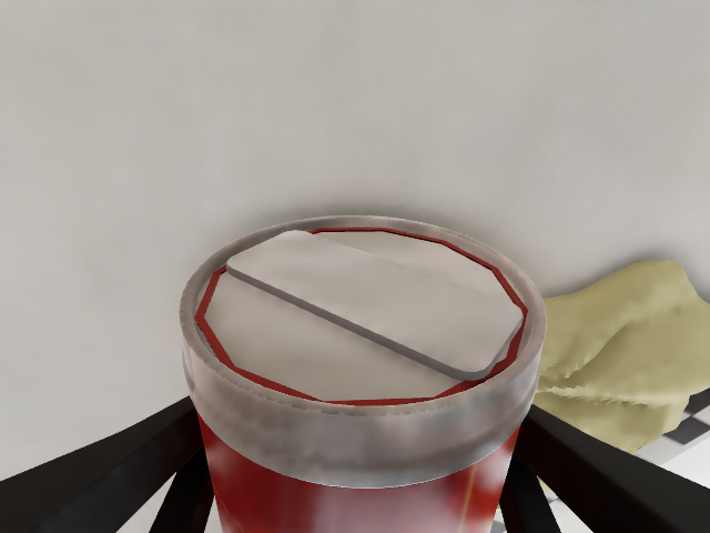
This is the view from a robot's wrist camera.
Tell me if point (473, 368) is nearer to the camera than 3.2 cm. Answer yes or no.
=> no
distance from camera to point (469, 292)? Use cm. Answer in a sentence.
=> It's about 8.0 cm away.
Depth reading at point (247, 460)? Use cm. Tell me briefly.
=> 6.4 cm, roughly.
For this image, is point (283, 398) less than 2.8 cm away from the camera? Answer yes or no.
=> no
